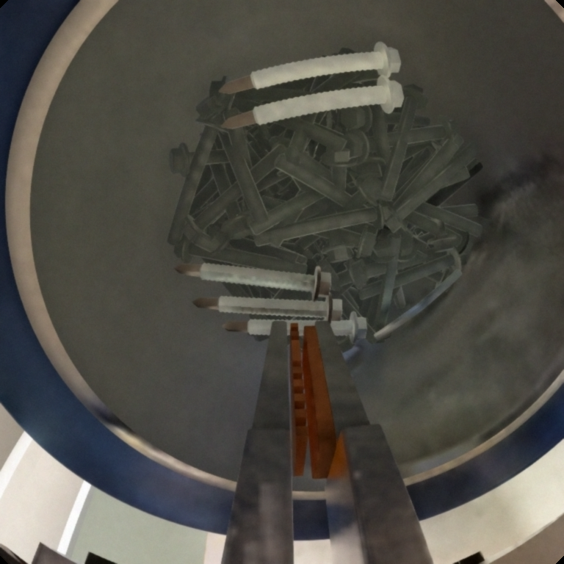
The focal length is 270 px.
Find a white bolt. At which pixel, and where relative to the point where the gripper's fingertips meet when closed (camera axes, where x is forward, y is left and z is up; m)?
(349, 98), offset (-0.011, -0.015, 0.072)

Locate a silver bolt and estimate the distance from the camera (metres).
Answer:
(277, 278), 0.092 metres

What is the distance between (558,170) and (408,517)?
8.9 cm

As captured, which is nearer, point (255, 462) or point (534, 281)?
point (255, 462)

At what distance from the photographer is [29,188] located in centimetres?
2.3

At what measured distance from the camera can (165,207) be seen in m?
0.097

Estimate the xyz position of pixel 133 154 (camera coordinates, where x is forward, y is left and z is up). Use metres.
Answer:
(0.062, 0.042, 0.036)

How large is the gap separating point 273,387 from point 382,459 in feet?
0.086

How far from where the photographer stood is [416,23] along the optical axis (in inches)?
1.65

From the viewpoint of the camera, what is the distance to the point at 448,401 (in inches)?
3.00

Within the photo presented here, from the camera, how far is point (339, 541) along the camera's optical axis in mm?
28

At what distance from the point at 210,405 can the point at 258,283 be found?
0.143 ft

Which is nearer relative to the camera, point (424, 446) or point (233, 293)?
point (424, 446)

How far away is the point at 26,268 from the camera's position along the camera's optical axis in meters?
0.027

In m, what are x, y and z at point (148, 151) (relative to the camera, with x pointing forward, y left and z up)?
(0.070, 0.041, 0.040)

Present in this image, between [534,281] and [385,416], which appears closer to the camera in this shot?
[534,281]

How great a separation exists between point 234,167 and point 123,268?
0.049 m

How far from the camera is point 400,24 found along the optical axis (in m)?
0.045

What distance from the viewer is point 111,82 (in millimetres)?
35
